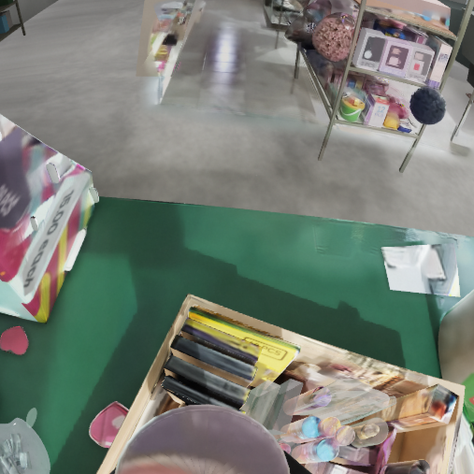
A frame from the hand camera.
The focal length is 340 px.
Q1. Distance of the white slip at pixel (415,267) from the gripper fingertips (centimetres)? Digits only.
A1. 41.7

Q2. My fingers vs the yellow card at pixel (282,355): how far apart, left to right (centimetres)?
A2. 5.6 to the right

